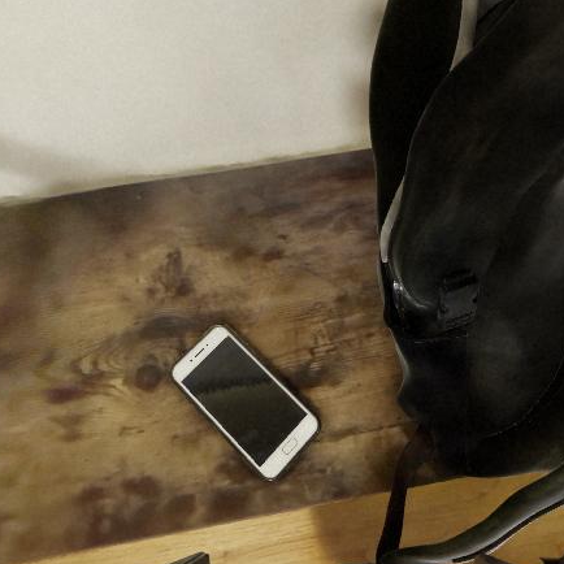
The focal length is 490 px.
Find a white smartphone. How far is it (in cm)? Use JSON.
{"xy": [226, 380], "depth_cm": 45.1}
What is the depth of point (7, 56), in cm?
40.1
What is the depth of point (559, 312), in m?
0.365
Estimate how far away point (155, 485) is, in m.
0.424
